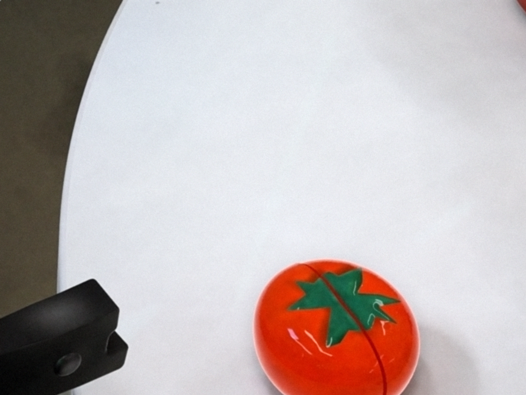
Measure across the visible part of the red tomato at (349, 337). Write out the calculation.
True span ≈ 5.9 cm
Edges: (253, 337), (419, 337)
Span in the image = 419 − 253 = 166 px
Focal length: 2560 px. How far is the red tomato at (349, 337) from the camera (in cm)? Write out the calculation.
Depth = focal length × true span / span in the image = 2560 × 5.9 / 166 = 91.0 cm
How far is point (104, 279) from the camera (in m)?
0.964
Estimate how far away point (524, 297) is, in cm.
98.1
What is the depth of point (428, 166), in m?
1.028
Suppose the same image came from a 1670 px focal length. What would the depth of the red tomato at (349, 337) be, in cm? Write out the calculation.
Depth = focal length × true span / span in the image = 1670 × 5.9 / 166 = 59.4 cm
